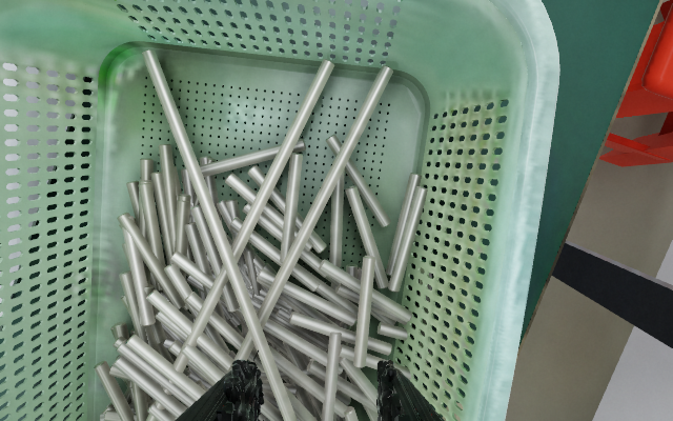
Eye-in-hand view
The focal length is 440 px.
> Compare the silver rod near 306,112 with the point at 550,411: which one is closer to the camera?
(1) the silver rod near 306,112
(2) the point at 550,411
(1) the silver rod near 306,112
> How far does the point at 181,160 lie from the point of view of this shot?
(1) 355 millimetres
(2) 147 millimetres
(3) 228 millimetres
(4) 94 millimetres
(3) 228 millimetres
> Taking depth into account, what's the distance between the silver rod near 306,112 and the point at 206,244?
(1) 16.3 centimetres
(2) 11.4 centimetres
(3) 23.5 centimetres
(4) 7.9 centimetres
(4) 7.9 centimetres
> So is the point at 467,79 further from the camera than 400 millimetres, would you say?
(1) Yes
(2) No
(2) No
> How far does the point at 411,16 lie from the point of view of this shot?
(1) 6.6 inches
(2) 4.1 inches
(1) 6.6 inches
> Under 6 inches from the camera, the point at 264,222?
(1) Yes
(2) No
(2) No
